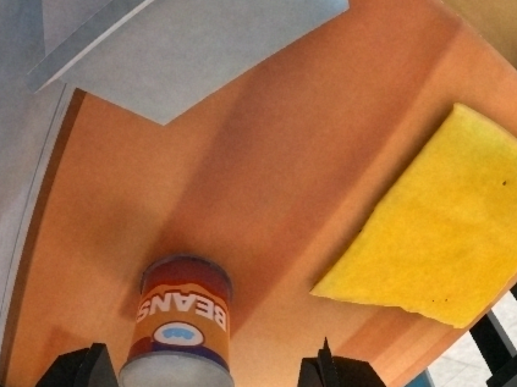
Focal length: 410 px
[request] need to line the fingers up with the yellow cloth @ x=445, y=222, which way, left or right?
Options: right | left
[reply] right
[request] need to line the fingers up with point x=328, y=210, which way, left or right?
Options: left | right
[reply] right
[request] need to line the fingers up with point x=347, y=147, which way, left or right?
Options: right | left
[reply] right
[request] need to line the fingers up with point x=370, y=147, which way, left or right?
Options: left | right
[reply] right
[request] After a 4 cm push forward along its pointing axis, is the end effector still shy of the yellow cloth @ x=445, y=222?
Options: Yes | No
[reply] Yes
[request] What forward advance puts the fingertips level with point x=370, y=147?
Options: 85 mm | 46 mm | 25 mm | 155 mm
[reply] 85 mm
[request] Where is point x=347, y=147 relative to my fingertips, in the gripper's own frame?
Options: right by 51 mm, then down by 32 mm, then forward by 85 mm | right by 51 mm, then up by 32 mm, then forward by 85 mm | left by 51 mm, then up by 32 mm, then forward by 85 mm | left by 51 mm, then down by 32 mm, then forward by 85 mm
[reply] right by 51 mm, then up by 32 mm, then forward by 85 mm
